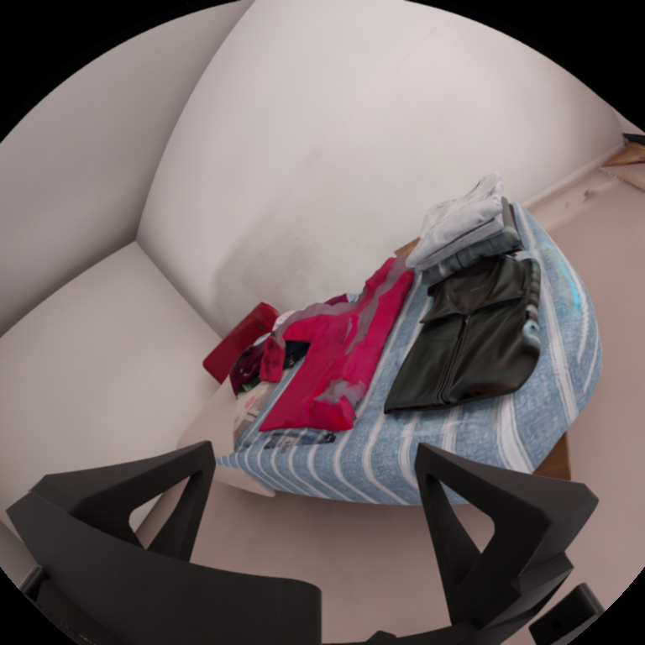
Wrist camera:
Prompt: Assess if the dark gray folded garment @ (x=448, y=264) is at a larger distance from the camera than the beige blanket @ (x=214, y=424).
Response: no

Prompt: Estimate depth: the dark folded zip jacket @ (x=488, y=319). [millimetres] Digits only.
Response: 404

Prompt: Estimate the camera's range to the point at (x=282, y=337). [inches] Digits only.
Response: 42.1

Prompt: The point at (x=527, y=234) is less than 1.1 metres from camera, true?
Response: yes

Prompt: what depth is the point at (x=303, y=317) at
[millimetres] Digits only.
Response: 1096

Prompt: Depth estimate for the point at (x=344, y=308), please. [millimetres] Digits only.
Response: 1094

